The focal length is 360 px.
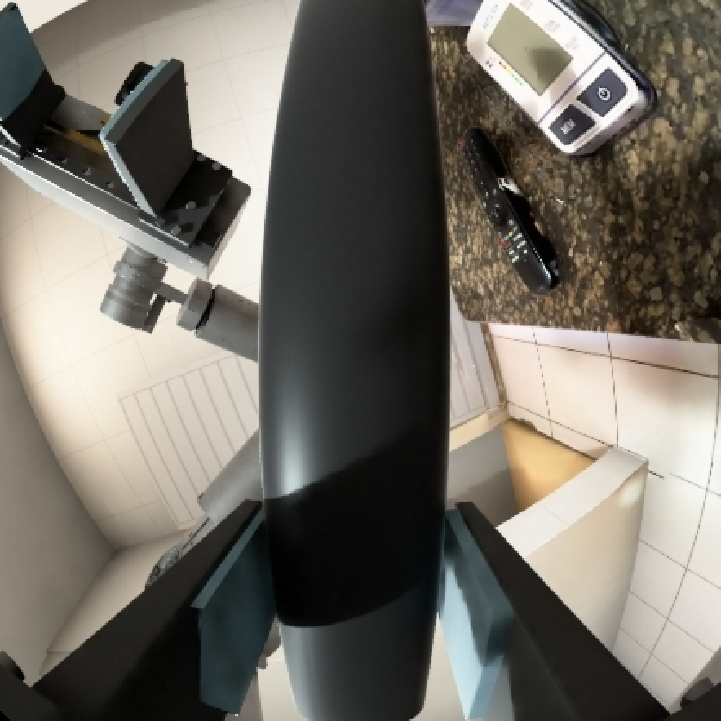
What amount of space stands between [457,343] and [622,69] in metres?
1.888

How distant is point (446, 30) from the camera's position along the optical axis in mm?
263

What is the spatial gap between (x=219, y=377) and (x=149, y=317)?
1.482m

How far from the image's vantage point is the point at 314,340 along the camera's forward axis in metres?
0.061

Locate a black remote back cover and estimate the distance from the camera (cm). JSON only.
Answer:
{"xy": [335, 315], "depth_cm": 6.1}

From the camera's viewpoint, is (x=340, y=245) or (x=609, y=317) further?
(x=609, y=317)

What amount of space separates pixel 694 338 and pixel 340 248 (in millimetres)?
276

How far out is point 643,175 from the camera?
17.2 cm

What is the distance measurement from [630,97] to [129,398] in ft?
6.738

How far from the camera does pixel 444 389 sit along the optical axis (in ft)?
0.214

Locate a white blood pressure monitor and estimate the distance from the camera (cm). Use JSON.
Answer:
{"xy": [522, 41], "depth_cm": 16.1}

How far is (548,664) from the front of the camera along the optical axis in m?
0.025

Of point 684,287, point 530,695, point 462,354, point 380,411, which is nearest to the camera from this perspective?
point 530,695

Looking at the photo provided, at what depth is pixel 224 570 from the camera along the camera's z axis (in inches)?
1.92

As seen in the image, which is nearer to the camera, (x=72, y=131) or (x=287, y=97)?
(x=287, y=97)

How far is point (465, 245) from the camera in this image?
1.458 ft

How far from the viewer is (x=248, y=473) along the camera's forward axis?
0.324 m

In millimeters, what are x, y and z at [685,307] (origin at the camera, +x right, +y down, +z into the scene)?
(235, -36, 182)

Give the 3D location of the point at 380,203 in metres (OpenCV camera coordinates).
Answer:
(0.004, -0.029, 0.061)
